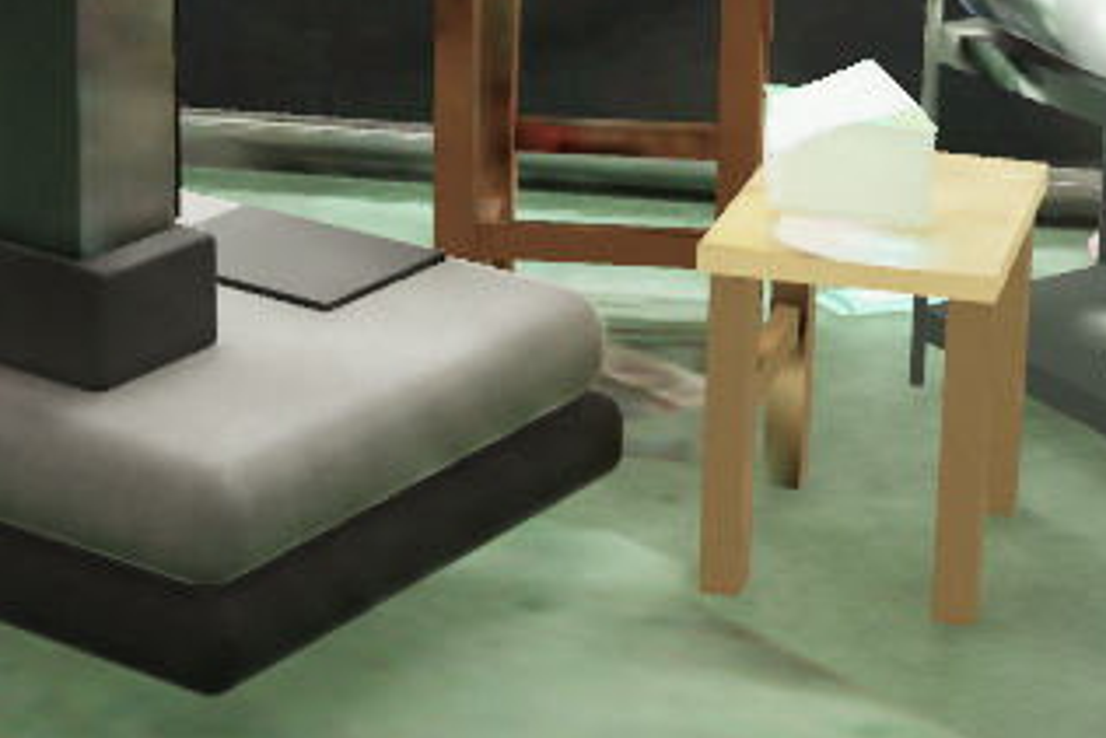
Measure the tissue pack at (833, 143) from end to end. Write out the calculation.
Actual span ≈ 12.3 cm
Edge pixels: (763, 143), (933, 143)
Span in pixels = 933 - 763 = 170 px
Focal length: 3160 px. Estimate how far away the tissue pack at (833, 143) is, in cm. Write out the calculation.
Depth = focal length * actual span / span in pixels = 3160 * 12.3 / 170 = 228.6 cm
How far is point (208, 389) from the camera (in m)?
2.14
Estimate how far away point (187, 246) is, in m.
2.18
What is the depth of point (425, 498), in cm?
219.2
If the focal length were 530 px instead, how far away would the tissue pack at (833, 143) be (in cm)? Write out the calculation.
Depth = focal length * actual span / span in pixels = 530 * 12.3 / 170 = 38.3 cm
